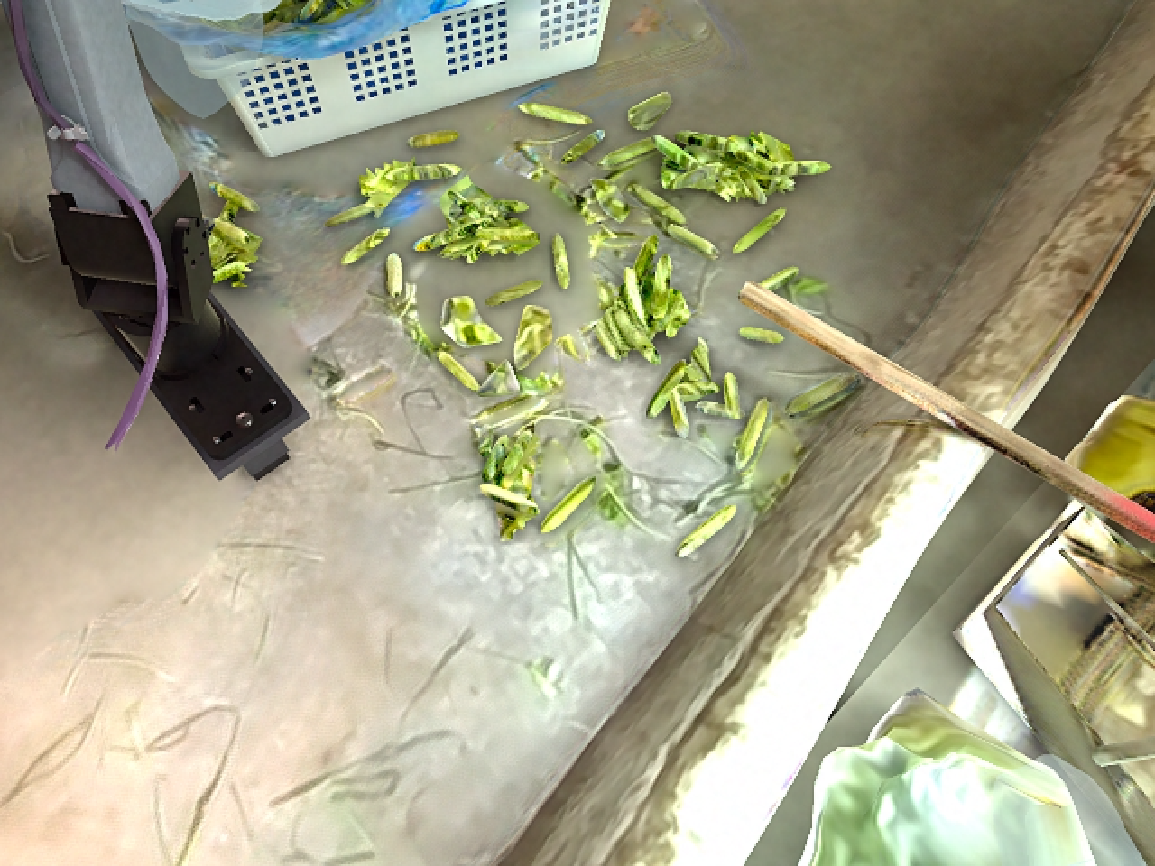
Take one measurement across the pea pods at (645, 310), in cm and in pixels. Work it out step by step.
Real size: about 10.6 cm
Edge pixels: (614, 358), (671, 272)
Size in the image = sqrt((671 - 614)^2 + (358 - 272)^2) = 103 px
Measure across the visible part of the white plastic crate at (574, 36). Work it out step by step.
Real size: about 43.1 cm
Edge pixels: (236, 113), (609, 7)
Size in the image = sqrt((609 - 236)^2 + (113 - 7)^2) = 388 px
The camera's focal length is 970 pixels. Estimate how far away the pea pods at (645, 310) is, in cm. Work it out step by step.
Depth = focal length * real size / size in the image = 970 * 10.6 / 103 = 99.8 cm
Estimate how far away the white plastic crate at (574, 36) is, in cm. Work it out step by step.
Depth = focal length * real size / size in the image = 970 * 43.1 / 388 = 107.8 cm
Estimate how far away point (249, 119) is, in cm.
101.9
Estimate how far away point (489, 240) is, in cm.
100.7
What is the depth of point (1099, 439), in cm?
88.5
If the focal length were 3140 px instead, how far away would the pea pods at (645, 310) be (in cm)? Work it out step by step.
Depth = focal length * real size / size in the image = 3140 * 10.6 / 103 = 323.1 cm
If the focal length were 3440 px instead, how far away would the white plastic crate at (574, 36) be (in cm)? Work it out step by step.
Depth = focal length * real size / size in the image = 3440 * 43.1 / 388 = 382.1 cm
